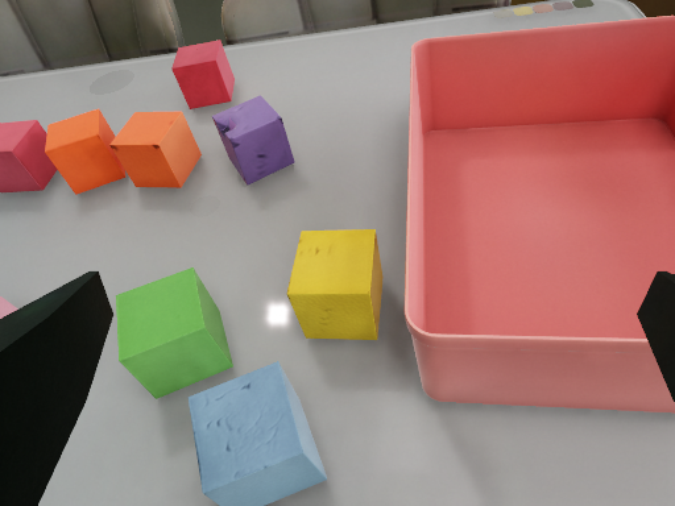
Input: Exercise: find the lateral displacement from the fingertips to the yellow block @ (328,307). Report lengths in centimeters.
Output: 1.3 centimeters to the left.
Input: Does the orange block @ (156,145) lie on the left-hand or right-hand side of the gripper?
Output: The orange block @ (156,145)? left.
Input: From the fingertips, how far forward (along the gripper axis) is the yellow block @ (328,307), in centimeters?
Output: Approx. 18.8 centimeters.
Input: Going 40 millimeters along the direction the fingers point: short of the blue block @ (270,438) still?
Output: Yes.
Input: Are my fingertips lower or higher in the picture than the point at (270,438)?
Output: In the picture, the fingertips appear higher than the point at (270,438).
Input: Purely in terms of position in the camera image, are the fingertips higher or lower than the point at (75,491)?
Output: The fingertips are higher in the camera image.
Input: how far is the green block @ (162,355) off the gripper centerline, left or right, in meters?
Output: Roughly 0.127 meters to the left for the green block @ (162,355).
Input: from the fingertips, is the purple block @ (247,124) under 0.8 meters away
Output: Yes.
